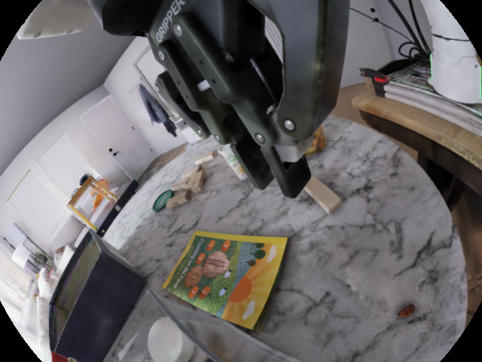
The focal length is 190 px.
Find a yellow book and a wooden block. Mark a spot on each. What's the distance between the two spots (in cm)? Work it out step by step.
Yellow book: at (208, 280), depth ≈ 24.2 cm
Wooden block: at (321, 195), depth ≈ 24.9 cm
Gap in the image plane ≈ 20.4 cm
Depth gap = 24.9 - 24.2 = 0.7 cm
Distance = √(gap in the image plane² + depth gap²) = √(20.4² + 0.7²) = 20.4 cm
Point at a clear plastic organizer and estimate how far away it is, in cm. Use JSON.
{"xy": [144, 312], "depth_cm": 12.1}
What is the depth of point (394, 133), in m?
0.377
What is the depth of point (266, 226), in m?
0.281
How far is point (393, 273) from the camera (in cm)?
13.4
